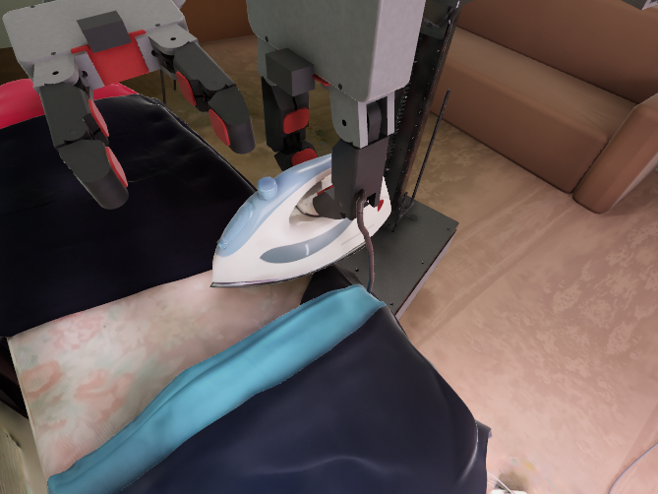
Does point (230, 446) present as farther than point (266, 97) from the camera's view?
No

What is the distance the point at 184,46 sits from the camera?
1.317 feet

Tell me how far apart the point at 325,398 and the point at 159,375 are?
192 millimetres

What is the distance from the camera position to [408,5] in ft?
0.792

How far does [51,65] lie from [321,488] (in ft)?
1.551

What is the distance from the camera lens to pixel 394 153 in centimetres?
116.5

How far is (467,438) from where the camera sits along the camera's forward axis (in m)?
0.408

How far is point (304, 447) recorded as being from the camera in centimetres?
33.7

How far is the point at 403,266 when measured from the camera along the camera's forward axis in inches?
46.32

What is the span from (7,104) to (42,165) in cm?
21.9

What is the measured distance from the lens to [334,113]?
1.060 ft

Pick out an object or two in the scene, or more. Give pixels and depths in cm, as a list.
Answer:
- turquoise garment [154,442]: 32.6 cm

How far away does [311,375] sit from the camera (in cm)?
37.2

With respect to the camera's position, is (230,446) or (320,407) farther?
(320,407)

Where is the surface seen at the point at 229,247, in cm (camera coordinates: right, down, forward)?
(-10.6, -0.1, 41.1)

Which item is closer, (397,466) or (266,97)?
(397,466)

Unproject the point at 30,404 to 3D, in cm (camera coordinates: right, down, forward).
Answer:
(-29.8, 15.7, 39.7)

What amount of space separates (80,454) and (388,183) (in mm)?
1063
